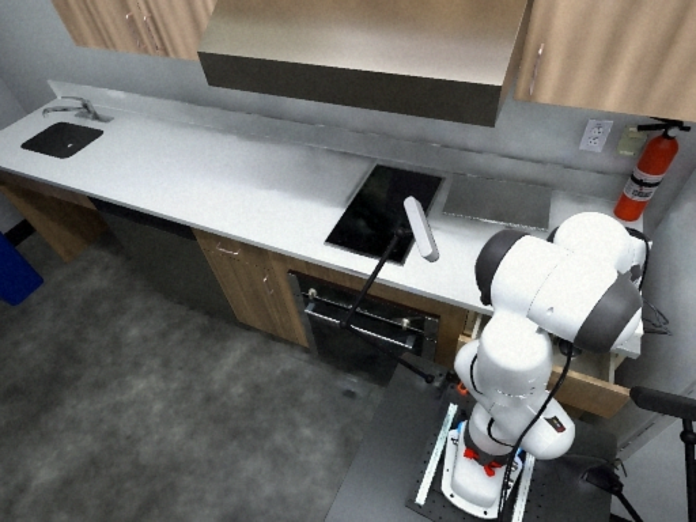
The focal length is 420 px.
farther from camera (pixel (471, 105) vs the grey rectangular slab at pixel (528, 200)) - the grey rectangular slab at pixel (528, 200)
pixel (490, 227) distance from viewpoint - 1.5 meters
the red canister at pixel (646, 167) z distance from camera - 1.3 meters
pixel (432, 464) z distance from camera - 1.1 meters
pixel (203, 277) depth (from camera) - 2.0 meters
